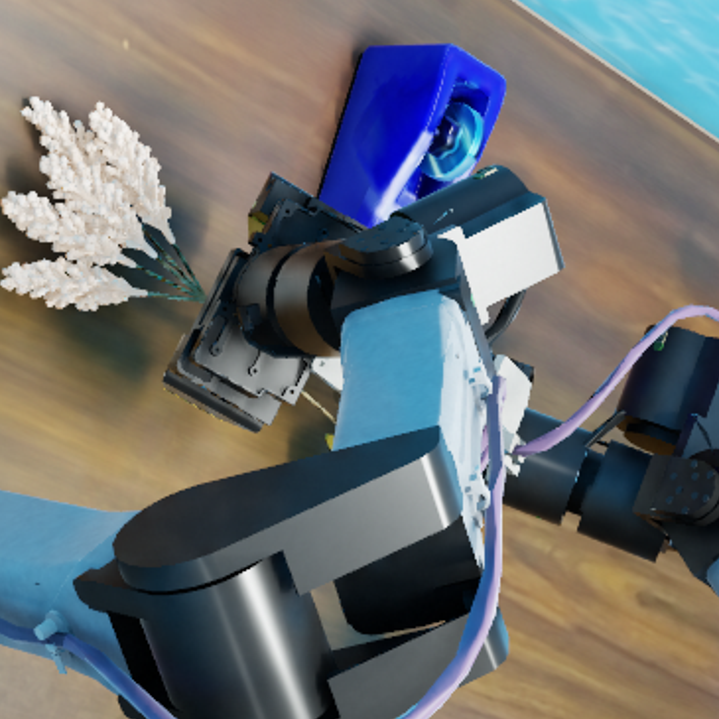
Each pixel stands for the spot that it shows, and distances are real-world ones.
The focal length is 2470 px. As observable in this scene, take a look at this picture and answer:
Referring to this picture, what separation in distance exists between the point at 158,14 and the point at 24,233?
15.0 centimetres

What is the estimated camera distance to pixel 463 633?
88.2 cm

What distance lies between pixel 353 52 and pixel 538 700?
0.445m

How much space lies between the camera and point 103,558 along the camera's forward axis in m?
0.914

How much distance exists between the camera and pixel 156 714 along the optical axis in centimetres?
88.0

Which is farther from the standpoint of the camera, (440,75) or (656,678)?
(656,678)

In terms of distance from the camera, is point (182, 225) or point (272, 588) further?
point (182, 225)

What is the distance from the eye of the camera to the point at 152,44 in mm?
1354

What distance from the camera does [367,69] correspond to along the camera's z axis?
1.452 meters

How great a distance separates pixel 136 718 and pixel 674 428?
54.4 centimetres

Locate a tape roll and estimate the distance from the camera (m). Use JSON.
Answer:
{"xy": [452, 132], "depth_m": 1.411}

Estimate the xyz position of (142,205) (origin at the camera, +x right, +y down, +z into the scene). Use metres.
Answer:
(-0.116, -0.082, 1.315)

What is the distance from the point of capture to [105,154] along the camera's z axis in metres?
1.296

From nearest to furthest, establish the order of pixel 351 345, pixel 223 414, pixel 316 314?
pixel 351 345 → pixel 316 314 → pixel 223 414

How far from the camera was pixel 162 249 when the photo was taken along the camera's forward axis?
1.331m

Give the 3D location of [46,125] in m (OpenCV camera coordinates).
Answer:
(-0.165, -0.124, 1.296)

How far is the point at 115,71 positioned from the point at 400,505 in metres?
0.522

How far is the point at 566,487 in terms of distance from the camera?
4.568ft
